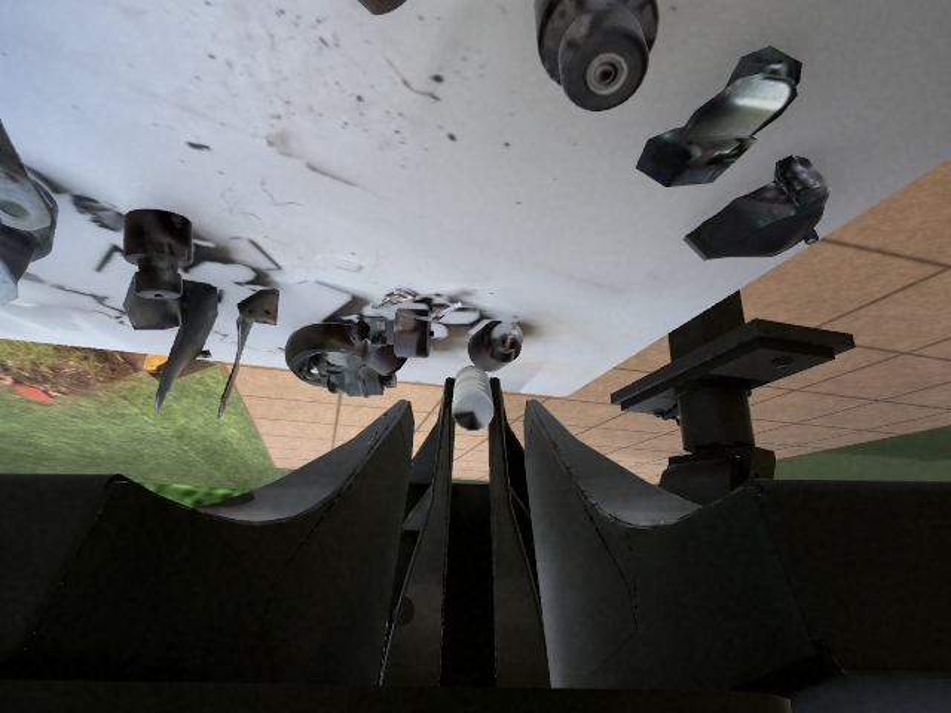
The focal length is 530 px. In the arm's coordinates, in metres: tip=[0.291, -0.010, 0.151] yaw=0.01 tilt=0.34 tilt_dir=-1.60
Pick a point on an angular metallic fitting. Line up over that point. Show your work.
Angular metallic fitting: pixel (716, 144)
Spot straight below the gripper: (477, 27)
Gap right in the picture ≈ 0.092 m
Gap up in the picture ≈ -0.025 m
Picture right, in the arm's axes = (cos(yaw), sin(yaw)) = (cos(0.01), sin(0.01)) = (1.000, 0.010)
Picture up, in the arm's axes = (-sin(yaw), cos(yaw)) = (-0.010, 1.000)
Move = gap right * picture right + gap up * picture up = 0.092 * (1.000, 0.010) + (-0.025) * (-0.010, 1.000) = (0.092, -0.024) m
Target = tip + move = (0.291, -0.010) + (0.092, -0.024) = (0.383, -0.034) m
Length of the move = sqrt(0.092^2 + (-0.024)^2) = 0.095 m
Lined up before the move (within 0.02 m)? 0.095 >= 0.02, so no
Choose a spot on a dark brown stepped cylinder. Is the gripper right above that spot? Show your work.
Dark brown stepped cylinder: pixel (165, 248)
Spot straight below the gripper: (477, 27)
Gap right in the picture ≈ -0.169 m
Gap up in the picture ≈ -0.105 m
Picture right, in the arm's axes = (cos(yaw), sin(yaw)) = (cos(0.01), sin(0.01)) = (1.000, 0.010)
Picture up, in the arm's axes = (-sin(yaw), cos(yaw)) = (-0.010, 1.000)
Move = gap right * picture right + gap up * picture up = -0.169 * (1.000, 0.010) + (-0.105) * (-0.010, 1.000) = (-0.168, -0.107) m
Target = tip + move = (0.291, -0.010) + (-0.168, -0.107) = (0.123, -0.117) m
Length of the move = sqrt((-0.168)^2 + (-0.107)^2) = 0.199 m
Lined up (within 0.02 m)? 0.199 >= 0.02, so no
